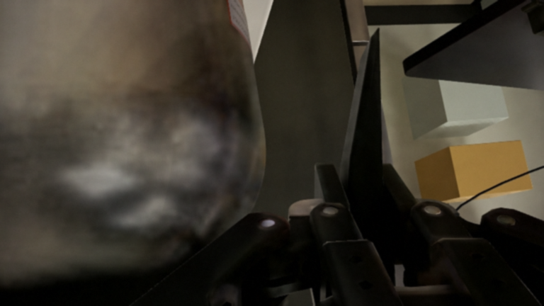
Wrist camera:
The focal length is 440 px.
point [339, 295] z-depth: 3 inches
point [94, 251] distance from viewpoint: 4 inches
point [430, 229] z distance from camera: 5 inches
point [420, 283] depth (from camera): 5 inches
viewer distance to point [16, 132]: 4 inches
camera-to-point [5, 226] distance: 4 inches
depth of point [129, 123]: 4 inches
